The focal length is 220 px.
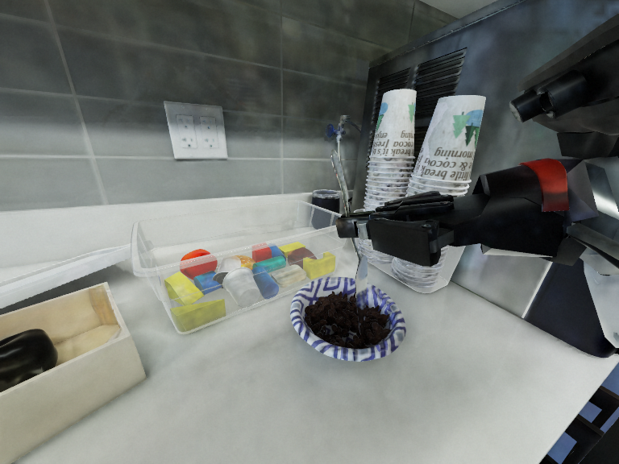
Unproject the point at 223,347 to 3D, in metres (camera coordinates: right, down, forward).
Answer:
(-0.108, 0.145, 0.274)

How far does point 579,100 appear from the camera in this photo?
0.109 meters

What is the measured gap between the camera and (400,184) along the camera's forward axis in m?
0.420

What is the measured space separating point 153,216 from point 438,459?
1.999ft

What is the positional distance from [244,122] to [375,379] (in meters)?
0.573

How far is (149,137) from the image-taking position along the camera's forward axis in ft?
1.533

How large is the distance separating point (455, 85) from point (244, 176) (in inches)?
19.09

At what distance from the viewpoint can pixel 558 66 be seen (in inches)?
4.60

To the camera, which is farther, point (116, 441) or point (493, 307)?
point (493, 307)

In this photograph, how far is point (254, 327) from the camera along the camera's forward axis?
306 millimetres

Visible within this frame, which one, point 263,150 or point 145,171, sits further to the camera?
point 263,150

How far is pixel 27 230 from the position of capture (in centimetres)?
41.9

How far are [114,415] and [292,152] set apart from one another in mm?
585

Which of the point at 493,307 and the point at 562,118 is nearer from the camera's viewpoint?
the point at 562,118

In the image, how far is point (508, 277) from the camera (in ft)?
1.129

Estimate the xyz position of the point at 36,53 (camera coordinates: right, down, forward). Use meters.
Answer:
(-0.458, -0.300, 0.367)

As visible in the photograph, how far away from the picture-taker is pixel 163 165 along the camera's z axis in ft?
1.622
